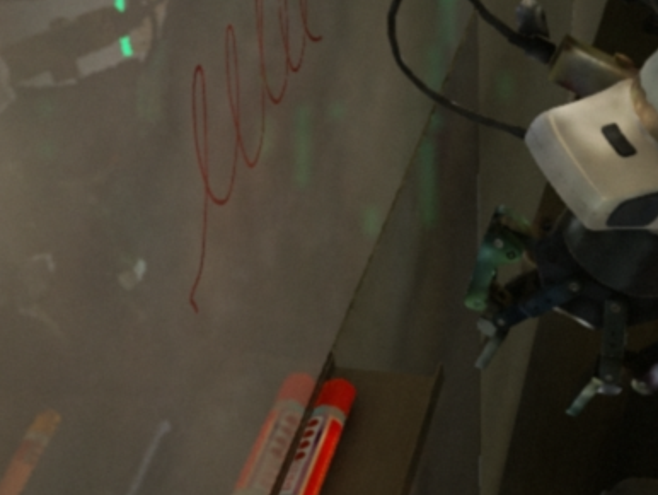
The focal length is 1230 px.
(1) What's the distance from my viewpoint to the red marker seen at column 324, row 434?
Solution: 79.3 cm.
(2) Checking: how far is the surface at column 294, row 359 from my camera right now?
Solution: 77.5 cm.
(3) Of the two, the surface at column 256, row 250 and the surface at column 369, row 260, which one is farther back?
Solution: The surface at column 369, row 260.
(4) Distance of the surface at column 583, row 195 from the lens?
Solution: 57.8 cm.
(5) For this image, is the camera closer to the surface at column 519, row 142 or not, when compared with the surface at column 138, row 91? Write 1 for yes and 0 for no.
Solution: 0
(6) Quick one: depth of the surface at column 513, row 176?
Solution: 170.9 cm.
